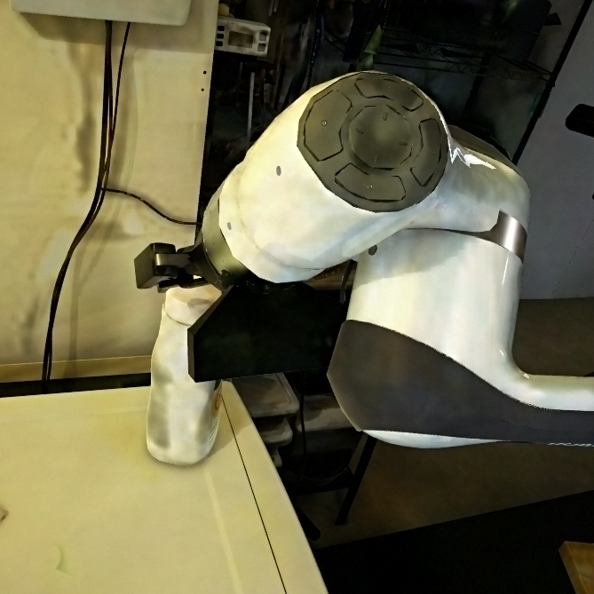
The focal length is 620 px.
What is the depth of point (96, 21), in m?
0.677
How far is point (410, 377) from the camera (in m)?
0.316
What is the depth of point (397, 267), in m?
0.337
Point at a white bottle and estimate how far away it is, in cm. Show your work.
Position in the image: (176, 403)
Endpoints: (150, 381), (221, 386)
Apparent size = √((221 - 150)² + (386 - 381)²) = 71 px
Real size ≈ 8.5 cm
Distance from the camera = focal length × real size / apparent size = 620 × 8.5 / 71 = 74.2 cm
